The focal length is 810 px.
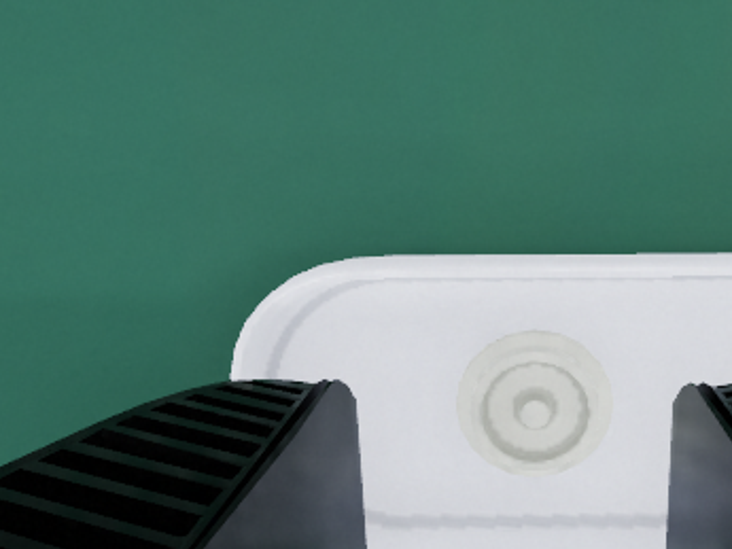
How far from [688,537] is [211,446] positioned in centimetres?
4.2

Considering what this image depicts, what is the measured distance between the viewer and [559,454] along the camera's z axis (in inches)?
3.62

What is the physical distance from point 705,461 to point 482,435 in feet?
0.110

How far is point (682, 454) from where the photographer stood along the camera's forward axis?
70 millimetres

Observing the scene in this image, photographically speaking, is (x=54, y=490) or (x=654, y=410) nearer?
(x=54, y=490)

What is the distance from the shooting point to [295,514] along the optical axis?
0.061 meters

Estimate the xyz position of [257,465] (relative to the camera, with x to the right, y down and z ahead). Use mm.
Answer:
(-7, 13, 57)

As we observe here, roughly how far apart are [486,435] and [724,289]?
32 millimetres

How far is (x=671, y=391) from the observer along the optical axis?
0.091 metres

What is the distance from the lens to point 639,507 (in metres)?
0.095

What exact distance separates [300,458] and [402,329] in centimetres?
3.4

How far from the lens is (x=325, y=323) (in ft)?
0.316

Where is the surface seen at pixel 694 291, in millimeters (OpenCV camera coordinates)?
(37, 2, 87)

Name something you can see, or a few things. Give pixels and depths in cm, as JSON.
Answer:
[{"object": "white remote case", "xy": [637, 316], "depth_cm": 8.9}]

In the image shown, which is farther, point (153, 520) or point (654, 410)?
point (654, 410)

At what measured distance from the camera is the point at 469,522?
0.323ft

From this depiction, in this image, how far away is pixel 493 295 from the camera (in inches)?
3.62

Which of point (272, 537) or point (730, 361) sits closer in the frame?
point (272, 537)
